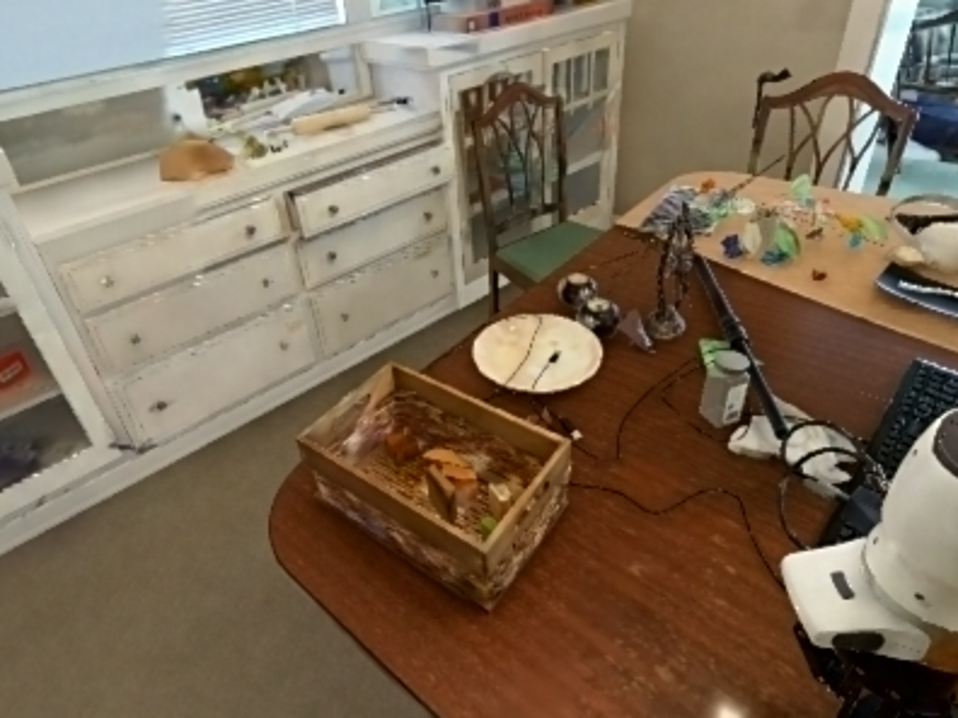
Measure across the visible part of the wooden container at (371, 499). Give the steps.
Real span: about 32.3 cm
Edge pixels: (340, 401), (543, 537)
Span in pixels = sqrt((543 - 340)^2 + (537 - 401)^2) = 244 px
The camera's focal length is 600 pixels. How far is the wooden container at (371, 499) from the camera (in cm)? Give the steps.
Distance from the camera = focal length * real span / span in pixels = 600 * 32.3 / 244 = 79.4 cm
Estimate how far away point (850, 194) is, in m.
1.506
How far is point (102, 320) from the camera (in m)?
1.731
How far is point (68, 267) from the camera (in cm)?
162.4
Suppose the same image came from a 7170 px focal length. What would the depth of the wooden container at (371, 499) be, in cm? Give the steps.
Distance from the camera = focal length * real span / span in pixels = 7170 * 32.3 / 244 = 949.1 cm
